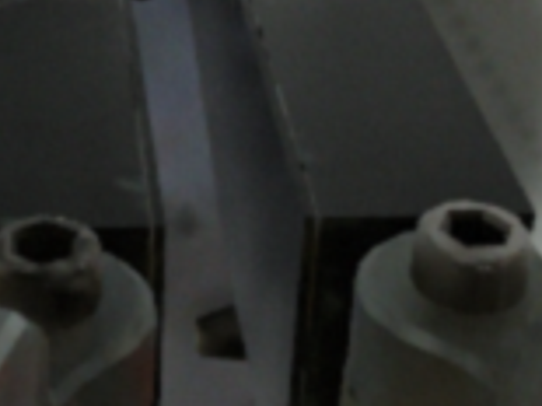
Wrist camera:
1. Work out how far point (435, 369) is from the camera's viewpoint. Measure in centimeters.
7 cm
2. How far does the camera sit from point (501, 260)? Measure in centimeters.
7 cm
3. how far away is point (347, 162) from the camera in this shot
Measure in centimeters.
8 cm
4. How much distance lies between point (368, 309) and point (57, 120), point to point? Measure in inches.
1 in
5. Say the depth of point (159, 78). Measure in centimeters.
16 cm
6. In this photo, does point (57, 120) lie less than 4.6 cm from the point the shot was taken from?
No
